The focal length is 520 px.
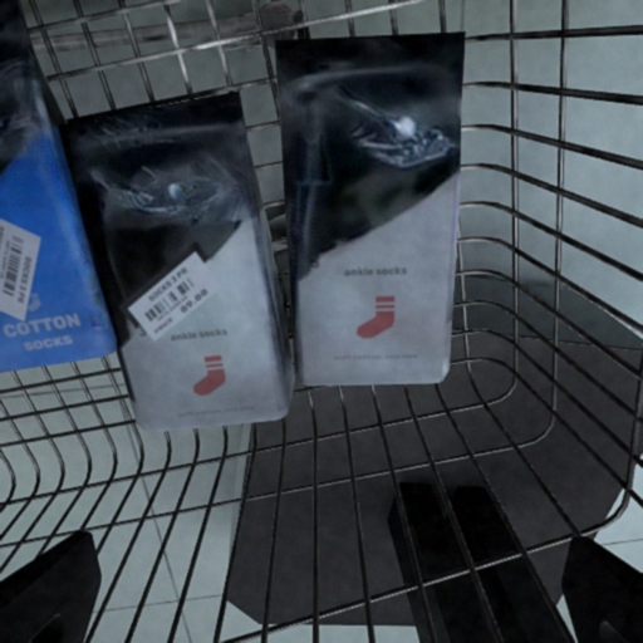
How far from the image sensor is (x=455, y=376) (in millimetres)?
709

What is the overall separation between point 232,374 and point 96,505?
17.2 cm

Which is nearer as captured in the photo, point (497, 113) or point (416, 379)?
point (416, 379)

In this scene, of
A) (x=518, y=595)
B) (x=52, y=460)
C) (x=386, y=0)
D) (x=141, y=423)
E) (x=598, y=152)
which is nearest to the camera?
(x=598, y=152)

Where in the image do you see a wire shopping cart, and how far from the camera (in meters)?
[627,496], 0.256 meters

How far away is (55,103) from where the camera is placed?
285 millimetres

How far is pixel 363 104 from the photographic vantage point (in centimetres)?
26.8

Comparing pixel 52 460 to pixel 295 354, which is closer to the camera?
pixel 295 354

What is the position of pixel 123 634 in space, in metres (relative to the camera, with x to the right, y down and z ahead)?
(-0.470, 0.745, 1.246)

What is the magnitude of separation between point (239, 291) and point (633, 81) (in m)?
0.79

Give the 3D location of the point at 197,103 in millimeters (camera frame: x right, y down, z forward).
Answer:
(-65, -115, 277)

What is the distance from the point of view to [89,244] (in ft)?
0.97

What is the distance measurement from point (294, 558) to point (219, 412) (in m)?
0.61

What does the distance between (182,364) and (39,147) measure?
13.9 cm

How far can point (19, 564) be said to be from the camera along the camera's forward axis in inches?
43.64

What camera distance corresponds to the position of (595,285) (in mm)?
941

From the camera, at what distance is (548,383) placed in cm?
73.1

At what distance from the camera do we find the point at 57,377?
0.92 metres
